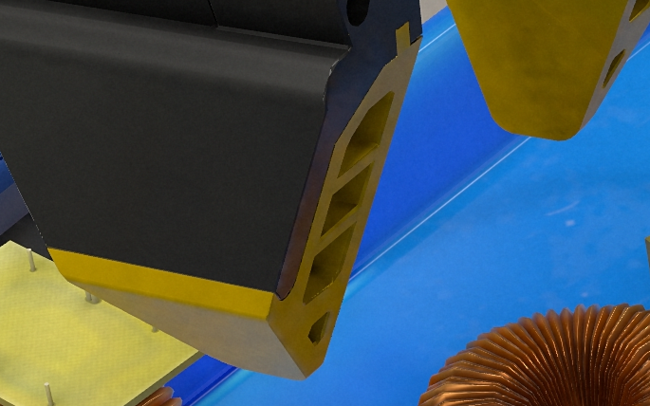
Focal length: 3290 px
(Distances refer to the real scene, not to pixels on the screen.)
How far is the spot at (448, 276) located from the spot at (10, 125)?

roughly 0.20 meters

How far is the spot at (377, 297) located from the spot at (22, 120)?

roughly 0.19 meters

How far is the spot at (138, 244) located from the spot at (585, 247)?

roughly 0.20 meters

Determine whether the spot at (480, 292) is positioned farther from the camera than the spot at (138, 244). Write 1 for yes and 0 for no.

1

Camera-to-spot at (22, 120) range?

roughly 0.44 meters

What is the depth separation between the spot at (10, 125) and the spot at (377, 297), the farther of the two?

roughly 0.18 meters

What's the camera depth reading for the spot at (448, 276)?

roughly 0.62 meters

